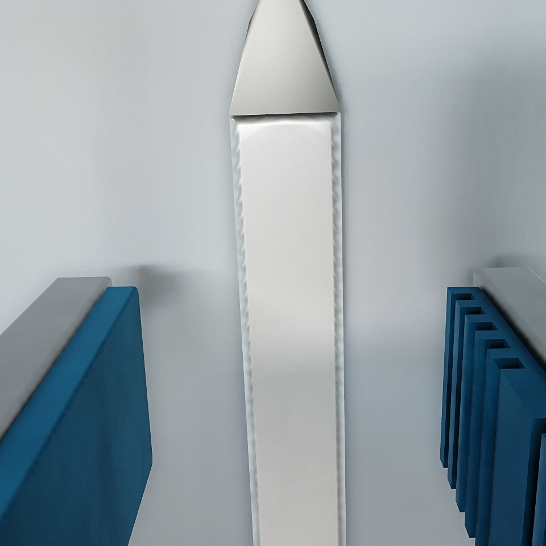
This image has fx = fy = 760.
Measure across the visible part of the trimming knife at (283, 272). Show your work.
Real size ~ 1.3 cm
Endpoints: (238, 273), (342, 272)
Size in pixels = sqrt((342 - 238)**2 + (273 - 272)**2) = 104 px
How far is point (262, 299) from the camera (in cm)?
9.3
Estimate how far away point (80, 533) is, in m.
0.06
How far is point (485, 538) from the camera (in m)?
0.07
